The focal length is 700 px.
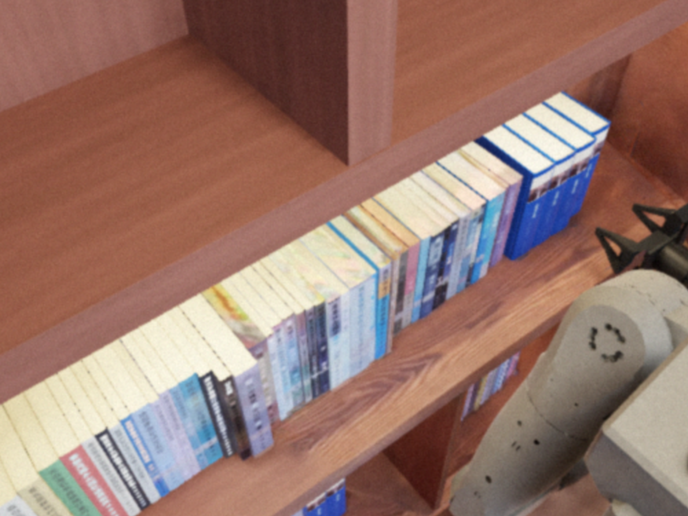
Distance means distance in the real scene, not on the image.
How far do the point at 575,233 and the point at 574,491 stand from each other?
124.4cm

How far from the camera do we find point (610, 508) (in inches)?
22.17

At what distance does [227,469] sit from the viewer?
3.393ft

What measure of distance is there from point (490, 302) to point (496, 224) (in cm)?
14.5

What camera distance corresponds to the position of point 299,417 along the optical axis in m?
1.090

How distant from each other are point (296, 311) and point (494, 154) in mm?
480

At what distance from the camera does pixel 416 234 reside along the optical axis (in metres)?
1.054

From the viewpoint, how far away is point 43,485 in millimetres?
792

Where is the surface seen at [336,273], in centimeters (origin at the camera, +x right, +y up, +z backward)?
(-1.1, -2.1, -97.2)

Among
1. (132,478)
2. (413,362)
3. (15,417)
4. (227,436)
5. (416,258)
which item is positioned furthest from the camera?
(413,362)

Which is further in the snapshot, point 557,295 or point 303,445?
point 557,295

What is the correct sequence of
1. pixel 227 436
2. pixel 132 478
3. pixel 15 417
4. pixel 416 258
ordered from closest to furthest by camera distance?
pixel 15 417
pixel 132 478
pixel 227 436
pixel 416 258

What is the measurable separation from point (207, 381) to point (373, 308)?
0.284m

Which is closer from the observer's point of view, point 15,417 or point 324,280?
point 15,417

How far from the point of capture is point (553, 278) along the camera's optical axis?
49.88 inches

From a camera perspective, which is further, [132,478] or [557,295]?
[557,295]

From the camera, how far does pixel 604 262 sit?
1291mm

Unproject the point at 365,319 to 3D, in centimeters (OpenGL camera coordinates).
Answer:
(3.1, -9.2, -103.6)

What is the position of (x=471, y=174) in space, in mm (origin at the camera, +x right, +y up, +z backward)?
(205, 135, -1144)

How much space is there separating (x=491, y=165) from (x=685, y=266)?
0.336 m

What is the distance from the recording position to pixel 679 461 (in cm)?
50.8

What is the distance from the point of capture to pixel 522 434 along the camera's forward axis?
2.903 ft

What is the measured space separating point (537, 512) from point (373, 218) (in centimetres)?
152.5
